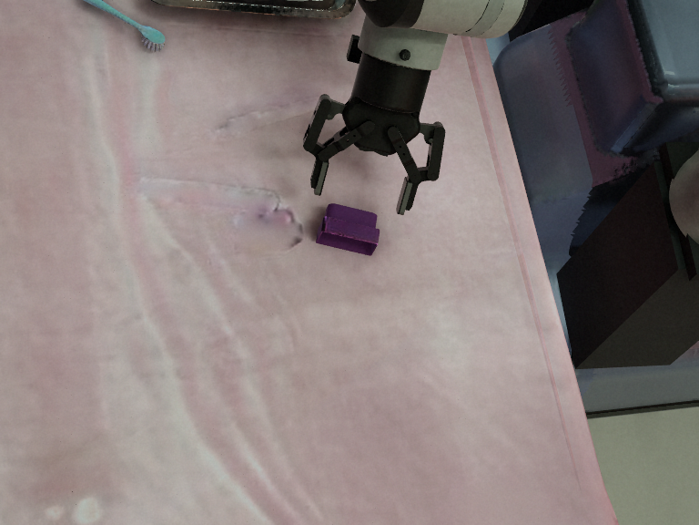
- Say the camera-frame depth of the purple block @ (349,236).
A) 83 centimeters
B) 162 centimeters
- B
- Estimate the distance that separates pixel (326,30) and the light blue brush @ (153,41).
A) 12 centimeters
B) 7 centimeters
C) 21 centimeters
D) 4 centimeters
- C
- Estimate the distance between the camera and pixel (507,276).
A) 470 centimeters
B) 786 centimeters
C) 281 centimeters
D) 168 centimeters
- D
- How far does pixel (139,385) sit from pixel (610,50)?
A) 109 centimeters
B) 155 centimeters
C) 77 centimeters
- C
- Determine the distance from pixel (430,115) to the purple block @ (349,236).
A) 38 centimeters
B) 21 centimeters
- B
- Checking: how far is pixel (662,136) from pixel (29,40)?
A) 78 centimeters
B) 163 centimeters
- A
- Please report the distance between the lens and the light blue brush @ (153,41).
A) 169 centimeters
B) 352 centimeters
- A
